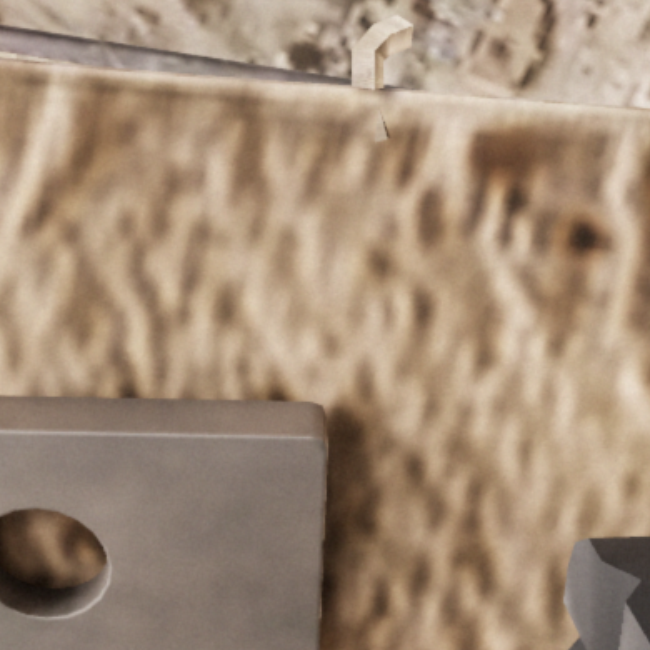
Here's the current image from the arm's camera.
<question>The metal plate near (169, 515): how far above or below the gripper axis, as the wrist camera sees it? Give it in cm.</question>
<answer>0.1cm up</answer>
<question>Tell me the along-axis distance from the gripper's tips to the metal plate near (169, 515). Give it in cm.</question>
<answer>About 1.4cm</answer>
